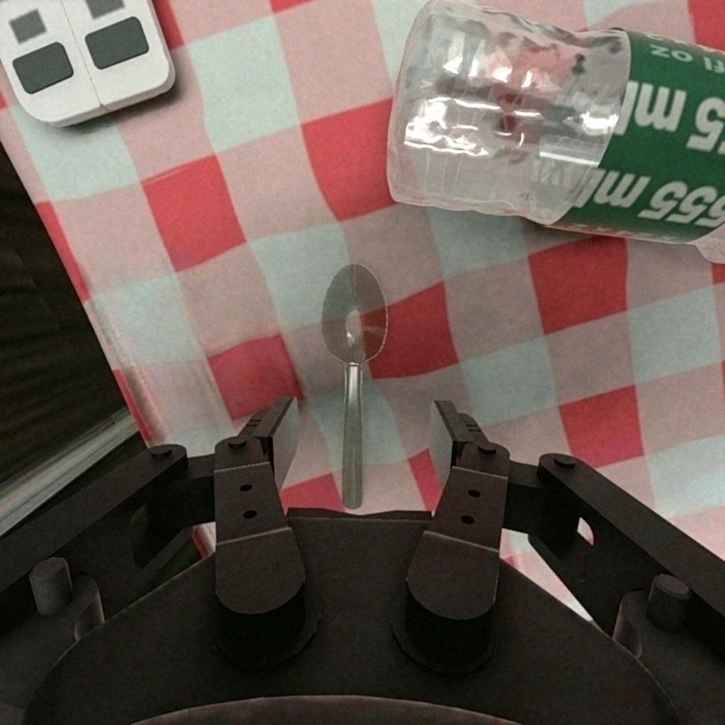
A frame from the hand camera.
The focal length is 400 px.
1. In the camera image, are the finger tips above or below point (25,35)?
In the camera image, the finger tips are below point (25,35).
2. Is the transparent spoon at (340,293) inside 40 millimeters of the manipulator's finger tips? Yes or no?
No
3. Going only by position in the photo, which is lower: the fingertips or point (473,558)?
In the photo, point (473,558) appears lower than the fingertips.
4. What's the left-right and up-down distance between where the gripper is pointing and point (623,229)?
Needs 91 millimeters to the right and 71 millimeters up to point at point (623,229).
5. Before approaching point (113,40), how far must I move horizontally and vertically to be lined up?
91 millimeters to the left and 137 millimeters up, roughly.
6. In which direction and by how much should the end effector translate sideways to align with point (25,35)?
Probably 123 millimeters to the left.
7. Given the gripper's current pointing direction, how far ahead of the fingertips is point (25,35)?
Roughly 30 millimeters.
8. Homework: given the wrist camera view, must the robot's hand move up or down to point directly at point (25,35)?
Direction: up.
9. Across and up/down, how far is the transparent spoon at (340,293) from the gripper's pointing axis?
To line the gripper up with the transparent spoon at (340,293) in its own frame, it should move 11 millimeters to the left and 45 millimeters up.
